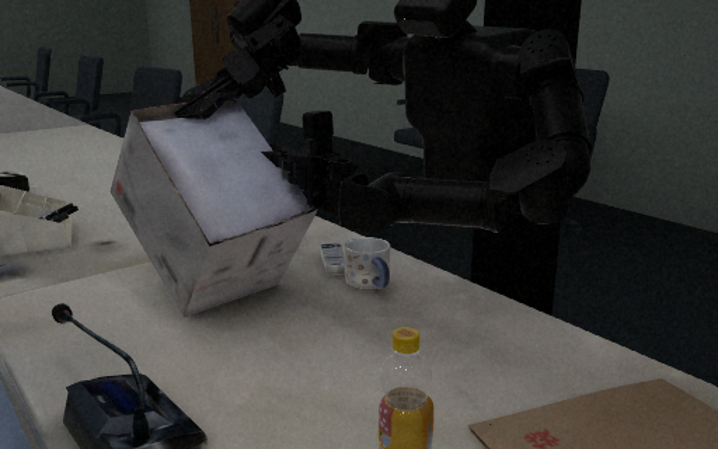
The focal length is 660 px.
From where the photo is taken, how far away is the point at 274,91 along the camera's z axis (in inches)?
55.08

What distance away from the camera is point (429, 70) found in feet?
4.570

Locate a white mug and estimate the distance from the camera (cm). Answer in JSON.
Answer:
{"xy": [375, 257], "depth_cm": 133.2}

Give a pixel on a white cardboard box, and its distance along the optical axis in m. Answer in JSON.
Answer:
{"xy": [184, 250], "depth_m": 1.162}

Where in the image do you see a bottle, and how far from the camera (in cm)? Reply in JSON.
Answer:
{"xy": [412, 401], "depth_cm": 71.1}

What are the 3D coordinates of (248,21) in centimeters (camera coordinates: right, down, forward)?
(-21.8, -40.2, 131.2)

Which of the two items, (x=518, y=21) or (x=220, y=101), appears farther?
(x=518, y=21)

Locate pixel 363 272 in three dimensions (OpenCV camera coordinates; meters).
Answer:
(0.010, 0.098, 1.343)

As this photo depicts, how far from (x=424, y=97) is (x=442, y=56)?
0.106 m

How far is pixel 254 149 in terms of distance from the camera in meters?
1.281

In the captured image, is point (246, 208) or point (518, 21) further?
point (518, 21)

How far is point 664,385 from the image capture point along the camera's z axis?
100.2 centimetres

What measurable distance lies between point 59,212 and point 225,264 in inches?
27.28

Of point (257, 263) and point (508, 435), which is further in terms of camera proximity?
point (257, 263)

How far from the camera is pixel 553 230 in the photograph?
166.6cm

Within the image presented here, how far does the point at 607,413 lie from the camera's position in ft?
3.061

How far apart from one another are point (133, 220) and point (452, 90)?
0.691 m

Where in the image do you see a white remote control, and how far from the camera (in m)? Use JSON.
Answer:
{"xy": [334, 258], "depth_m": 1.458}

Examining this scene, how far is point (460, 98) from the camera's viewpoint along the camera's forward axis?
4.412 feet

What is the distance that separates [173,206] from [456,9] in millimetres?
652

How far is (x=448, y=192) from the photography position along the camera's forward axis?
1053 millimetres
